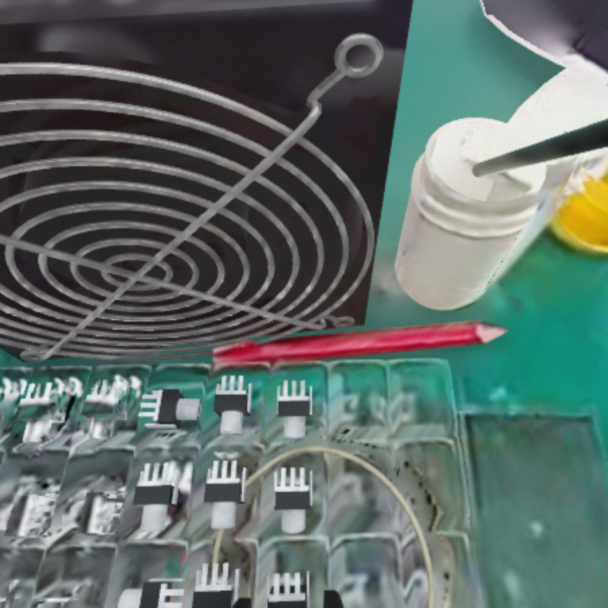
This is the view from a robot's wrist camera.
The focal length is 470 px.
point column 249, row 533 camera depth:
0.138m.
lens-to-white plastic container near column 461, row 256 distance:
0.137m.
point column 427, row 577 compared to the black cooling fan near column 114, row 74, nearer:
The black cooling fan near column 114, row 74.
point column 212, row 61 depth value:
0.072m.
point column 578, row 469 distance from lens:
0.145m.
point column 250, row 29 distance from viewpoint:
0.067m.
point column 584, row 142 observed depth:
0.070m.
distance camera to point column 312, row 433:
0.151m.
